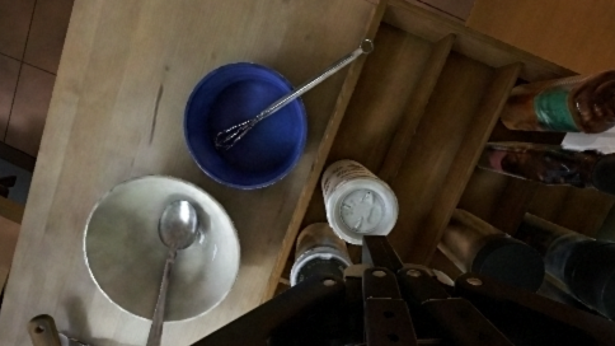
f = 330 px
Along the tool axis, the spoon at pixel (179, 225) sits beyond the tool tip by 17 centimetres.
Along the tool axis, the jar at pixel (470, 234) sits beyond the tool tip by 11 centimetres.
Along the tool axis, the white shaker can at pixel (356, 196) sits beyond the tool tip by 7 centimetres.
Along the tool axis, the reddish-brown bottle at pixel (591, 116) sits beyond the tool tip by 8 centimetres.
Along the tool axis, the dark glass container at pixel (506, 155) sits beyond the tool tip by 13 centimetres.
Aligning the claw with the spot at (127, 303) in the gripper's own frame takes 21 centimetres to the left and 11 centimetres down.
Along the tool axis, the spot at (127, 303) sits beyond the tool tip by 13 centimetres.
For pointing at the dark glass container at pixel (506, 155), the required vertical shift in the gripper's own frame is up.
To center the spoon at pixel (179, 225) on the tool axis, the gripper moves 17 centimetres to the left and 5 centimetres down.
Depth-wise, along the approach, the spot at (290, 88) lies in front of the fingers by 14 centimetres.
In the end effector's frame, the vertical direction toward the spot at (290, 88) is up.
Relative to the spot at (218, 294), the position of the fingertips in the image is higher.
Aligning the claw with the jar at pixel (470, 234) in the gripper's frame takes 10 centimetres to the right and 3 centimetres down.
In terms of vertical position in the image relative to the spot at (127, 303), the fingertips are further up.
